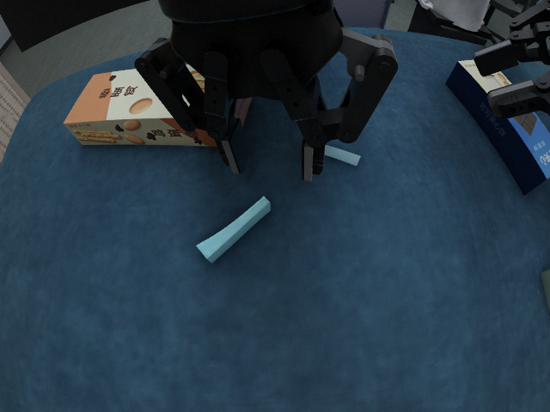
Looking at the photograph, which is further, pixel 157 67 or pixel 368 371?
pixel 368 371

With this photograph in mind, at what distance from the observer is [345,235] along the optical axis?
25.8 cm

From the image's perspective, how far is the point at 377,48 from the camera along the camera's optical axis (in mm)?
103

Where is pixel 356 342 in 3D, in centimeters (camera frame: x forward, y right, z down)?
(21.8, 7.2, 12.2)

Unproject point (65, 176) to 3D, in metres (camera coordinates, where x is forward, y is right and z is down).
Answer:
(0.293, -0.277, -0.039)

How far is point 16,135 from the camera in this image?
1.096ft

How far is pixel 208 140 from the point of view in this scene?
28.9cm

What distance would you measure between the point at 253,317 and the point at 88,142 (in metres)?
0.303

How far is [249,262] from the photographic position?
0.250 m

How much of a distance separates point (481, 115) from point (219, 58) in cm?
37.8

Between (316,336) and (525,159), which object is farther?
(525,159)

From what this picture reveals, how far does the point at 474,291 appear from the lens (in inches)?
9.04

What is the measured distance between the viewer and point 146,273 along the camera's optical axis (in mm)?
245

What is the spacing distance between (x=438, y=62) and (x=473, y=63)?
0.077 meters

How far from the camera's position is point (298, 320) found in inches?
8.99

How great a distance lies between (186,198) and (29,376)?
302 mm

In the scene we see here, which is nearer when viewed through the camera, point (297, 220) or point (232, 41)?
point (232, 41)
